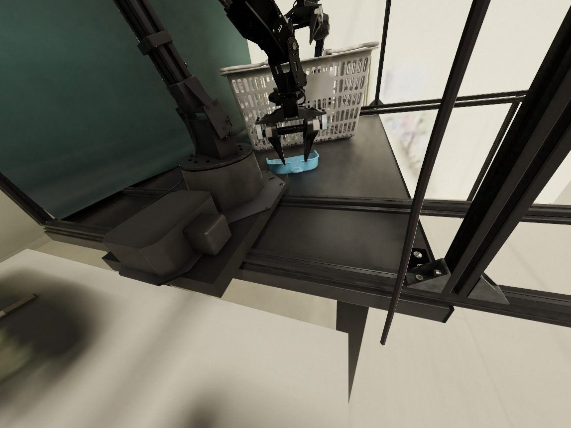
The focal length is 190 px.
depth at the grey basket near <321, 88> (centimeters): 55.2
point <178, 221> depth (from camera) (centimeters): 22.0
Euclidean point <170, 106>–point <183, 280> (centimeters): 69.5
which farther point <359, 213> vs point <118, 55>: point <118, 55>
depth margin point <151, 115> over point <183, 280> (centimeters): 38.0
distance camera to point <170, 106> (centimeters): 65.6
